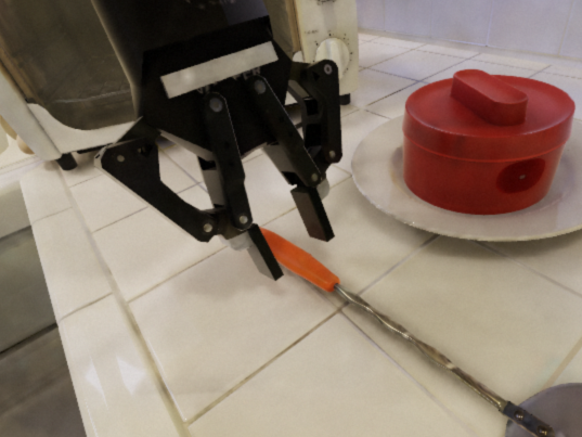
Estimate the camera's range to the red lidded container at pixel [517, 136]. In metres, please. Digits only.
0.207
Compare the depth of pixel [11, 410] and pixel [266, 150]; which is closer to the camera?
pixel [266, 150]
Is pixel [209, 183] set back farther from the camera than pixel [441, 87]? True or false?
false
Find the distance between the red lidded container at pixel [517, 136] and pixel [263, 28]. In metres, please. Digits only.
0.160
From this vantage point, how far off is pixel [551, 222]? In metres, please. Digits only.
0.206
Report the depth value at pixel [263, 28]. In metres, please. Digits only.
0.195
